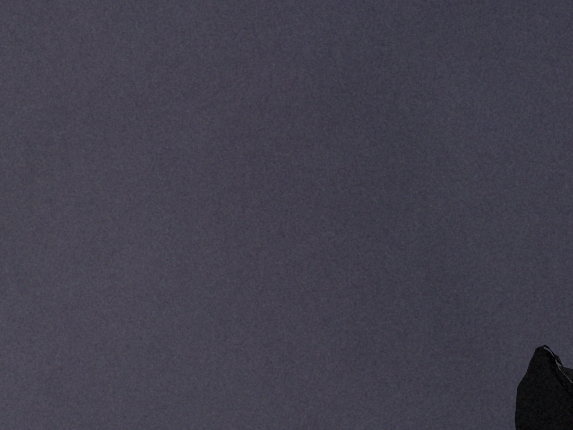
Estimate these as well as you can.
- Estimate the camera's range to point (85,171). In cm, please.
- approx. 59.4 centimetres
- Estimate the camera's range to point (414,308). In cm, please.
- approx. 51.5 centimetres
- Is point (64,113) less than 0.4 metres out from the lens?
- no
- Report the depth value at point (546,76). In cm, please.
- approx. 55.3 centimetres
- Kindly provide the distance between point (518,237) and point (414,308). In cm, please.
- approx. 6.2 centimetres
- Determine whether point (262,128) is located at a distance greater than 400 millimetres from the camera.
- yes
